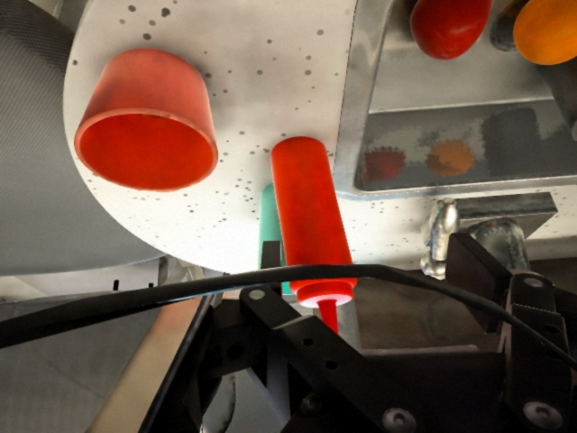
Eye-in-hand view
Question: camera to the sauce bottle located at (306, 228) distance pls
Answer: 8.2 inches.

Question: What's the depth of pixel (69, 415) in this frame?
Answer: 21.5 inches.

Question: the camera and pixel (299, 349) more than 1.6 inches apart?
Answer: Yes.

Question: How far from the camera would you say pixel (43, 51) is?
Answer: 11.4 inches.

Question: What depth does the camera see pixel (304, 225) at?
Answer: 8.2 inches.

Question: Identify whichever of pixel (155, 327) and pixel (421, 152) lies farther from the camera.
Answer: Pixel (421, 152).

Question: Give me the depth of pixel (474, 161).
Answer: 11.9 inches.

